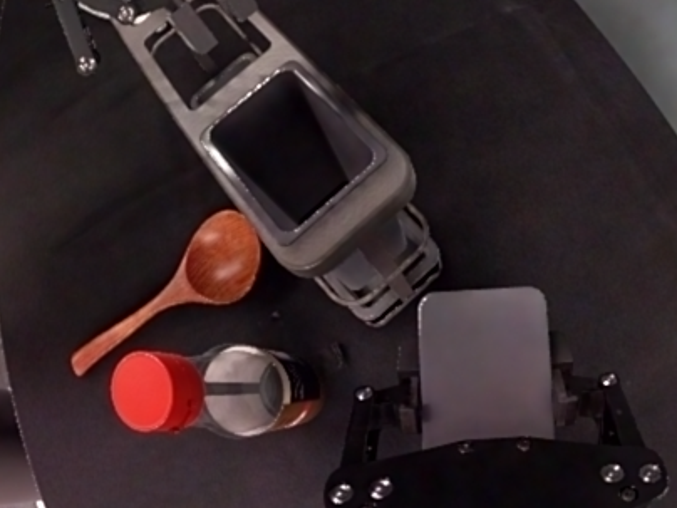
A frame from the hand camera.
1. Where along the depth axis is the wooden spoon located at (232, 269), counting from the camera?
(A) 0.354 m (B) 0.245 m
A
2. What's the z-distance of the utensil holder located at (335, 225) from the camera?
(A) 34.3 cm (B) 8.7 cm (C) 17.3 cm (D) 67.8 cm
C
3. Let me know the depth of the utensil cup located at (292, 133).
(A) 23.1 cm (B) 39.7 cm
A
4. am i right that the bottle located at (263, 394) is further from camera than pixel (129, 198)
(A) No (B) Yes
A
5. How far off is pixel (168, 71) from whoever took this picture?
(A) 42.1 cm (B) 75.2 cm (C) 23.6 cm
A
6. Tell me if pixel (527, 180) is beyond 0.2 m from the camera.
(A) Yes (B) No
A
